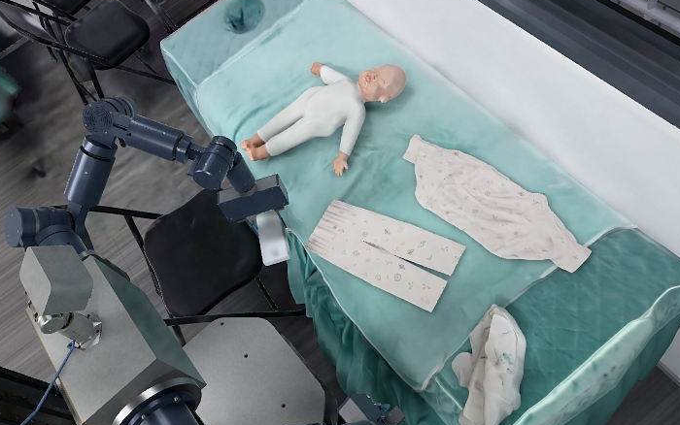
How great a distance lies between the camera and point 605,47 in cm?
111.2

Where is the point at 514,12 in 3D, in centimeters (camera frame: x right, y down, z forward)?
(37.3, -42.9, 124.5)

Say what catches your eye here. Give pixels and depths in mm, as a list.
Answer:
- white printed baby trousers (372, 256): 1480 mm
- crumpled baby garment (493, 361): 1236 mm
- printed baby jacket (494, 199): 1474 mm
- baby doll (346, 107): 1650 mm

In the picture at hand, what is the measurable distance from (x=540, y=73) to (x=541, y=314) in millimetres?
547

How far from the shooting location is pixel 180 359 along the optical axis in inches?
45.15

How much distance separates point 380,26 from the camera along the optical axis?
1.926 metres

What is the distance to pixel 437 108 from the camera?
1.668 metres

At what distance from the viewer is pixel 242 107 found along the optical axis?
6.117 ft

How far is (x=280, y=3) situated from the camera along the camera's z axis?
207.7 centimetres

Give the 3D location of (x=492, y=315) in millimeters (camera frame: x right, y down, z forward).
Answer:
(337, 230, 1294)

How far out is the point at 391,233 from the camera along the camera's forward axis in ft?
4.918

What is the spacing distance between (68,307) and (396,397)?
0.827 m

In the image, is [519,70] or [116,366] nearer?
[116,366]

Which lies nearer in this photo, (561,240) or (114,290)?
(114,290)

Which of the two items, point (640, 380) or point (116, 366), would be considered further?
point (640, 380)

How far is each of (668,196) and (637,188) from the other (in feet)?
0.269

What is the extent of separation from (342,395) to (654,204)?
1.182m

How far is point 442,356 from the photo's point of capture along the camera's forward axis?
1.326 metres
